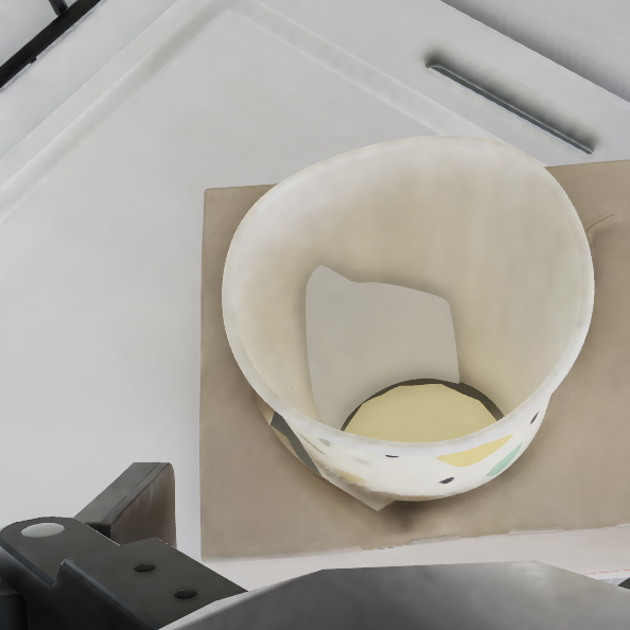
Which way should I jog the tool to line it up with the burner grate, left or right?
left

After going 10 centimetres forward, am I still short of the burner grate?
Yep

What's the sideways correction so the jaws line up with the surface at (242, 321) (cm)? Use signs: + is left.
4.1

Would the jaws have to travel up or down in the wrist-cam image to be aimed directly at the burner grate?
up

